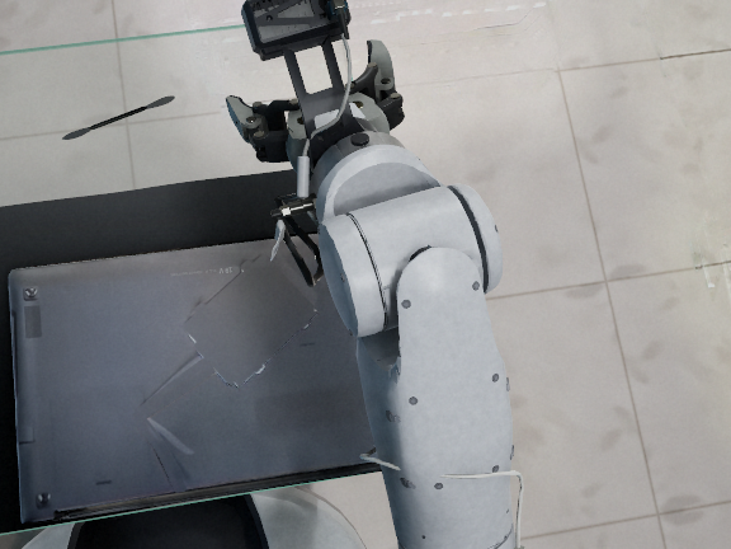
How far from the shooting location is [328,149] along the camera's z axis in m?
0.56

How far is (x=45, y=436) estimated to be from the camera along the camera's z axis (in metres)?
0.77

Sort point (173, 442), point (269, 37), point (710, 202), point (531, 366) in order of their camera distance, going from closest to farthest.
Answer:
point (269, 37)
point (173, 442)
point (531, 366)
point (710, 202)

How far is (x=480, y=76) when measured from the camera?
174.3cm

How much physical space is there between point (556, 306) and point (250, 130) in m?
1.14

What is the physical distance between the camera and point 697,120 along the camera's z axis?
5.816ft

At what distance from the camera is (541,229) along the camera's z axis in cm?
169.0

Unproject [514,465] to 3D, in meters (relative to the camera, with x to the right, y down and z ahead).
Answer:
(0.282, 0.362, 1.590)

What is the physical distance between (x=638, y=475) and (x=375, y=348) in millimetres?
1226

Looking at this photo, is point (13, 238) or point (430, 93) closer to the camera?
point (13, 238)

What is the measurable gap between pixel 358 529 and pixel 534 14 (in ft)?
3.65

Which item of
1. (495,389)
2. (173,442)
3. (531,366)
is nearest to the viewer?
(495,389)

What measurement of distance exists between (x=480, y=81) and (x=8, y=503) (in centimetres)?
127.8

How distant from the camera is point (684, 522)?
1.60 metres

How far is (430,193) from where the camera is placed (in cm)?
51.2

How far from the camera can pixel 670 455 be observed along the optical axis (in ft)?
5.33

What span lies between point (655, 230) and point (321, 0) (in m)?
1.32

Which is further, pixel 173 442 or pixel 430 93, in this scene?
pixel 430 93

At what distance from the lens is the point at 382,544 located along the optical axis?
153.7 centimetres

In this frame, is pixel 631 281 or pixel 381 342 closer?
pixel 381 342

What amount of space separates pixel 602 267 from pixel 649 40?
0.52 metres

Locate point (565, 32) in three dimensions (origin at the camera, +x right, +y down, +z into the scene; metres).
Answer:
(0.423, -0.513, 1.783)

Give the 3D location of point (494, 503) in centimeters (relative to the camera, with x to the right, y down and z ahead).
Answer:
(8.2, 14.7, 53.7)
